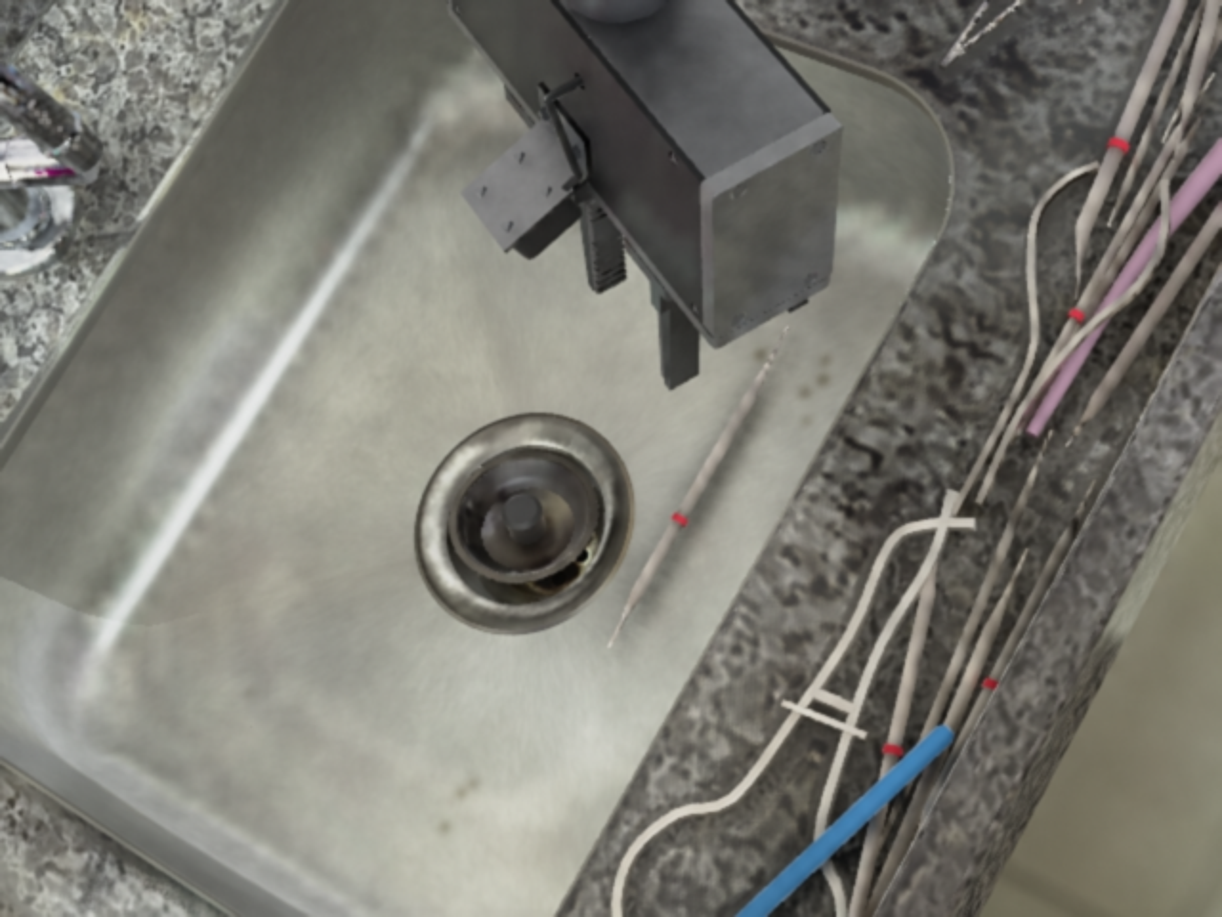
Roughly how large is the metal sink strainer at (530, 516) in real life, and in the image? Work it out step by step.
Physical size: about 6.4 cm
Edges: (449, 516), (597, 516)
Apparent size = 597 - 449 = 148 px
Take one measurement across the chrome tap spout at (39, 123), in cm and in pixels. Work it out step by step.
Physical size: about 1.6 cm
Edges: (28, 139), (57, 100)
Apparent size = sqrt((57 - 28)^2 + (139 - 100)^2) = 49 px
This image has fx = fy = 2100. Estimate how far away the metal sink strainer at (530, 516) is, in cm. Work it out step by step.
Distance from the camera = focal length * physical size / apparent size = 2100 * 6.4 / 148 = 90.8 cm
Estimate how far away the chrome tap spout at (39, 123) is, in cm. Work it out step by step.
Distance from the camera = focal length * physical size / apparent size = 2100 * 1.6 / 49 = 68.6 cm
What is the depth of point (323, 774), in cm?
86.8
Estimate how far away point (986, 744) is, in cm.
64.9
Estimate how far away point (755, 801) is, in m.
0.685
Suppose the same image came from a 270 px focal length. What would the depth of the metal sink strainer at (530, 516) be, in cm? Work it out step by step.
Distance from the camera = focal length * physical size / apparent size = 270 * 6.4 / 148 = 11.7 cm
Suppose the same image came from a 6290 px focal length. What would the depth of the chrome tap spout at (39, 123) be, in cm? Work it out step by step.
Distance from the camera = focal length * physical size / apparent size = 6290 * 1.6 / 49 = 205.4 cm
